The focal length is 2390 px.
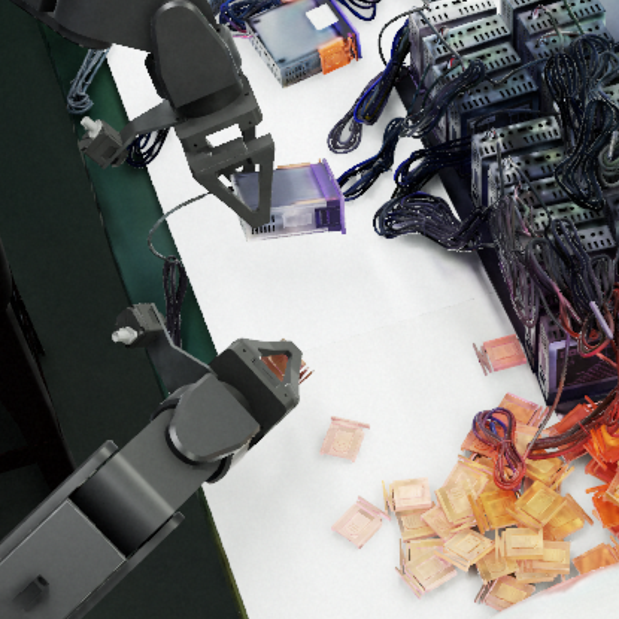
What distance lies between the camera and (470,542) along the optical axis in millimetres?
1819

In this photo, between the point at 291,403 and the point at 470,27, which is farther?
the point at 470,27

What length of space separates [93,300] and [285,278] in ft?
3.223

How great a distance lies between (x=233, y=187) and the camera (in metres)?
1.925

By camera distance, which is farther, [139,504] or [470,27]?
[470,27]

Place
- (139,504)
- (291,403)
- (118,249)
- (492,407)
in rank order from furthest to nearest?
(118,249) → (492,407) → (291,403) → (139,504)

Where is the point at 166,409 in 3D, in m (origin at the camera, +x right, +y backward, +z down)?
(-0.105, -1.750, 0.073)

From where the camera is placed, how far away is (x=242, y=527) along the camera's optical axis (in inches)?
73.14

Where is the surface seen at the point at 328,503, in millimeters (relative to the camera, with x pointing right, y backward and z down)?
(15, -1867, 151)

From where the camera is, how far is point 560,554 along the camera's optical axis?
1.809m

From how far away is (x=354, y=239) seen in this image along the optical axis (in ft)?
6.660

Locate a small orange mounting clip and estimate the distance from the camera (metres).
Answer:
(498,357), 1.937 metres

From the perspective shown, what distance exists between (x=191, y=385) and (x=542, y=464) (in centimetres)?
29.1

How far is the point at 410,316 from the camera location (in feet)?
6.479

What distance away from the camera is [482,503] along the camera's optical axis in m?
1.832

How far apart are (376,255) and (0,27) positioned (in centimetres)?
137.9

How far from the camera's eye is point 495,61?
2035 mm

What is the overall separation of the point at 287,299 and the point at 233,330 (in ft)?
0.177
